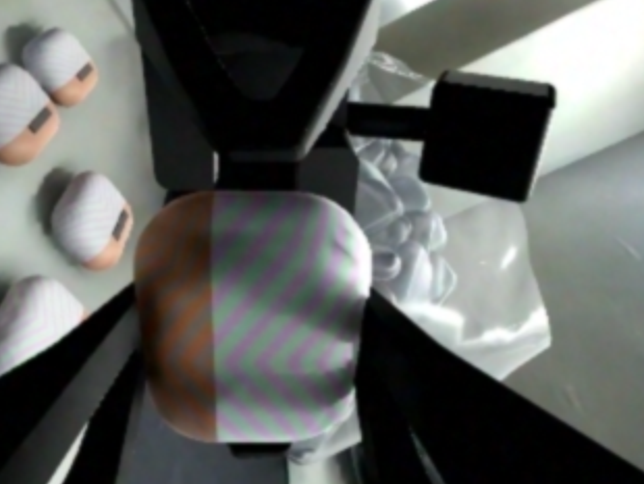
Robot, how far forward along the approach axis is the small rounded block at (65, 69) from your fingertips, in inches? 9.5 in.
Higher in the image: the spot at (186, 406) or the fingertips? The fingertips.
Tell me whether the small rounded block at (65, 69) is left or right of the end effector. Left.
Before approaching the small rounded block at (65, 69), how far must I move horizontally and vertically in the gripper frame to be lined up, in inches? 4.7 in to the left and 0.8 in down.
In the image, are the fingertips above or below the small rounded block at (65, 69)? Below.
